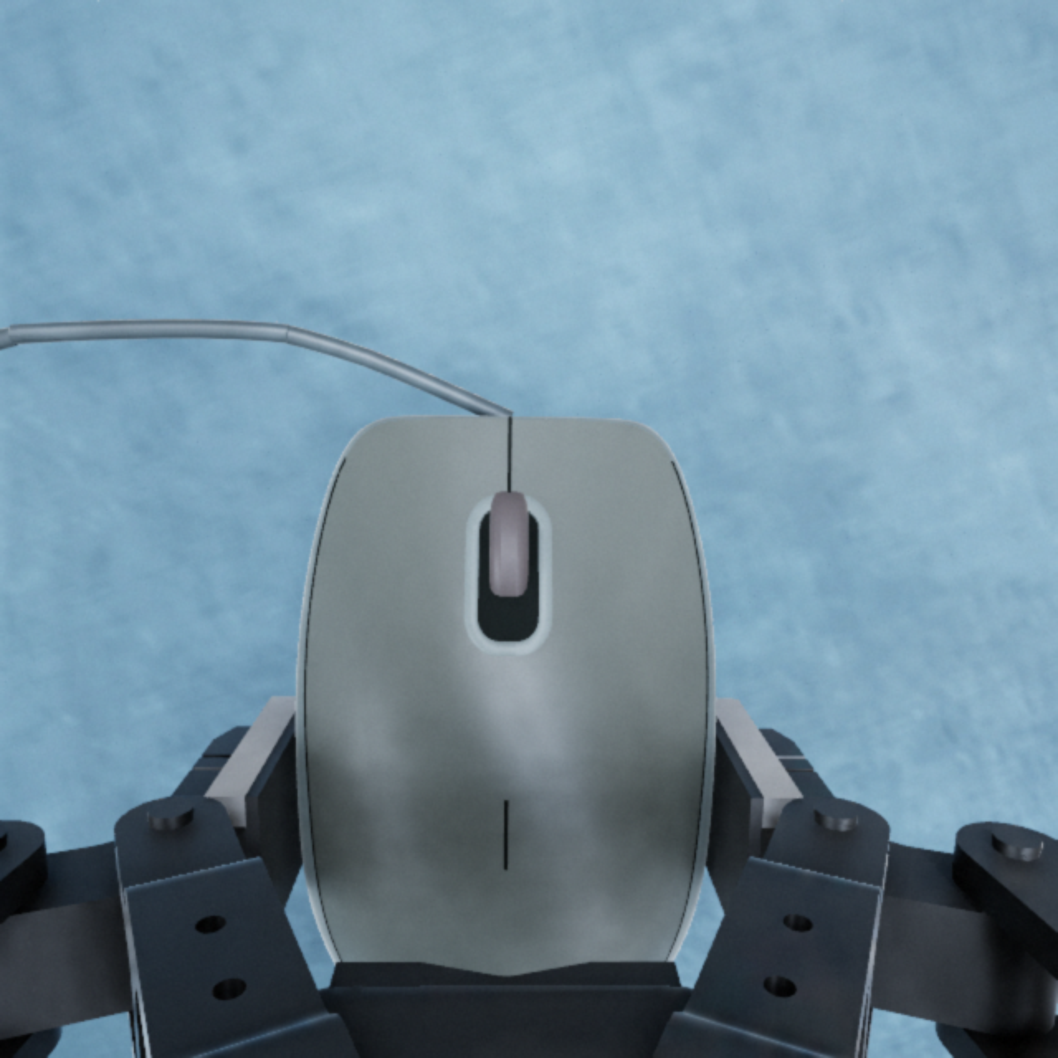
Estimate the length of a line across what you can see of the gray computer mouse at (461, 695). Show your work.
Physical span ≈ 5.8 cm
Opposite edges: (295, 695), (715, 695)
Span in pixels = 715 - 295 = 420 px
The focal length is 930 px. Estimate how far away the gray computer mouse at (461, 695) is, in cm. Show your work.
Depth = focal length · physical span / span in pixels = 930 · 5.8 / 420 = 12.8 cm
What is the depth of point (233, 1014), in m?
0.068
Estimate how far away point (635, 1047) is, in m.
0.073
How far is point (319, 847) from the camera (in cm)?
12.8
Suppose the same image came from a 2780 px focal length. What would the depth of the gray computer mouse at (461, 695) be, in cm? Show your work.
Depth = focal length · physical span / span in pixels = 2780 · 5.8 / 420 = 38.4 cm
